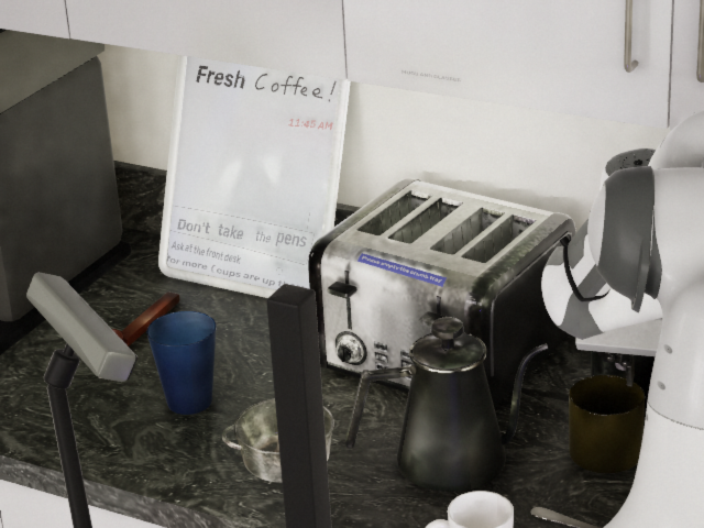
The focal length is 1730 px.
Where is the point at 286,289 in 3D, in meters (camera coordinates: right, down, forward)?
(-0.048, 0.019, 1.275)

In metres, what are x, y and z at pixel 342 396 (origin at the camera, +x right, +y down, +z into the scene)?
(-0.012, 0.176, 2.294)

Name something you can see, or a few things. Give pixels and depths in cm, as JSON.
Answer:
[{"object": "black gooseneck kettle", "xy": [465, 422], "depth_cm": 206.6}, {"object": "blue cup", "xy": [175, 334], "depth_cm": 228.8}, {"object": "silver butter knife", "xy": [538, 514], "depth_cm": 203.8}]

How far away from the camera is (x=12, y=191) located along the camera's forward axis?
239.4 cm

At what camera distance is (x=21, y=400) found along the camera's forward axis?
7.628 ft

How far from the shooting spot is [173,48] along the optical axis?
2158mm

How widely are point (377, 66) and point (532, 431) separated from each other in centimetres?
51.6

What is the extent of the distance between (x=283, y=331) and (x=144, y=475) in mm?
934

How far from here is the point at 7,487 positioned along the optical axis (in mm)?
2247

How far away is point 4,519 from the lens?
227.9cm

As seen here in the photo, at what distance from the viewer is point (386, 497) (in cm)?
208.9

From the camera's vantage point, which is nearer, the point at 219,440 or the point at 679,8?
the point at 679,8

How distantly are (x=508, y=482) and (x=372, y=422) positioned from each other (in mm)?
218

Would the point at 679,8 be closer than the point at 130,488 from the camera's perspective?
Yes

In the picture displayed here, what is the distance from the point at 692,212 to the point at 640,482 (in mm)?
219

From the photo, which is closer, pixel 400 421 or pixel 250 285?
pixel 400 421

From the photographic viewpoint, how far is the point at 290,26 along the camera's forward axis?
2060 mm

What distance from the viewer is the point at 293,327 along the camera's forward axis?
1.265m
